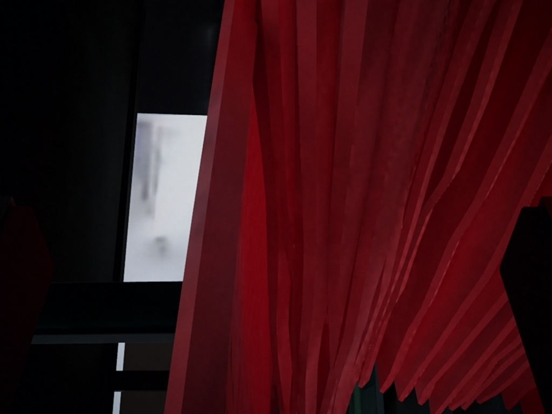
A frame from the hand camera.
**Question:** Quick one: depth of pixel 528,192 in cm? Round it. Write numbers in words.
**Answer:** fifteen centimetres

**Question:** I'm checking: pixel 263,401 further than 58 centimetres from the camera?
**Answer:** nope

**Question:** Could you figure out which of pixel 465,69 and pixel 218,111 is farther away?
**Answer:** pixel 465,69

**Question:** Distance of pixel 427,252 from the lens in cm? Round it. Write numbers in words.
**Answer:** twenty-two centimetres

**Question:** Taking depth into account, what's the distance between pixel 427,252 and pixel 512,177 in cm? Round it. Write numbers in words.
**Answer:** six centimetres

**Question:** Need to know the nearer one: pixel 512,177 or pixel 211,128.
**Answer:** pixel 211,128

